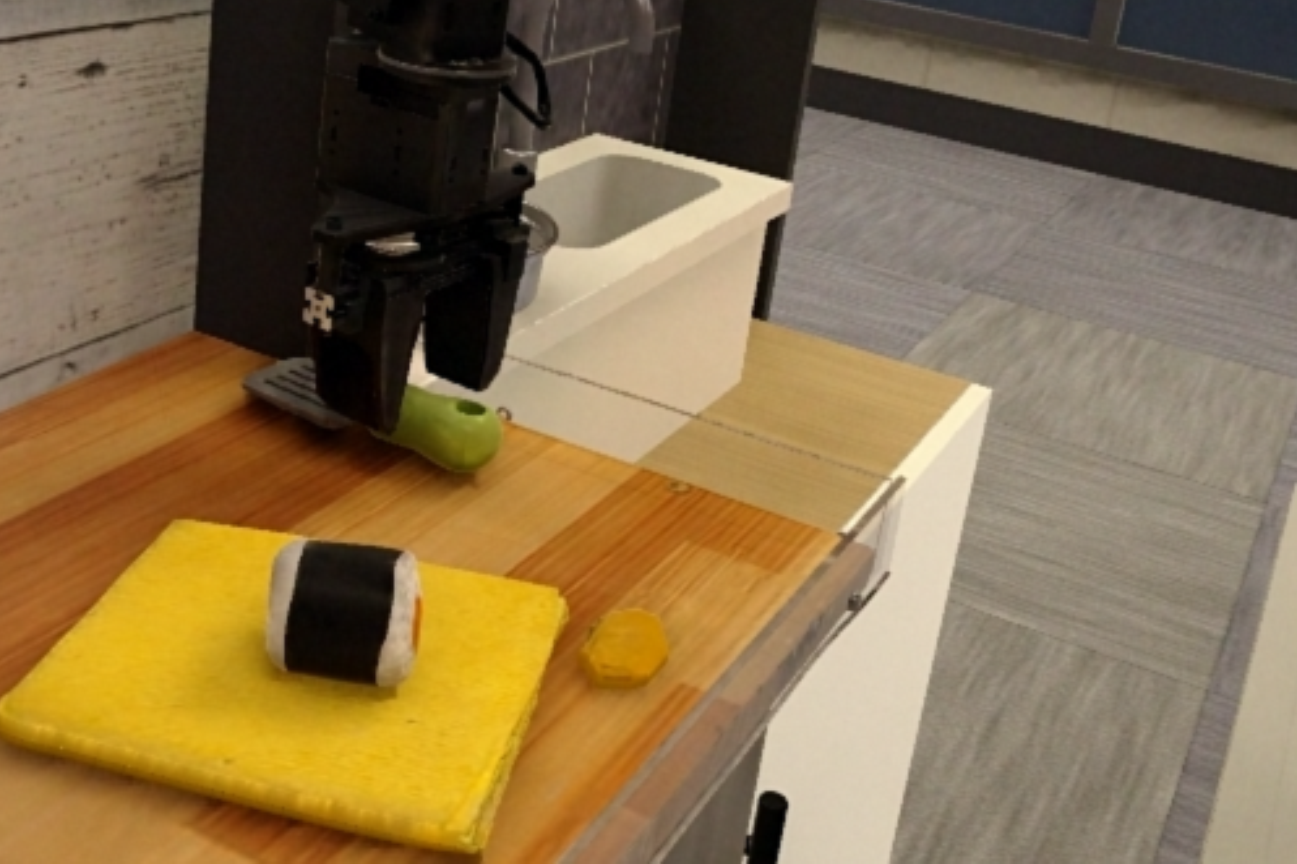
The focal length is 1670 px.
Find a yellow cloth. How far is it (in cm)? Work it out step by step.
Location: (155, 661)
Endpoints: (68, 632), (527, 725)
Apparent size = √((527 - 68)² + (725 - 632)²) = 468 px
True size ≈ 11.1 cm
Distance from the camera = focal length × true size / apparent size = 1670 × 11.1 / 468 = 39.6 cm
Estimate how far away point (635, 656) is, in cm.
42.1
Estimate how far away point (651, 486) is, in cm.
52.5
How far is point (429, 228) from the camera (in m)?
0.485
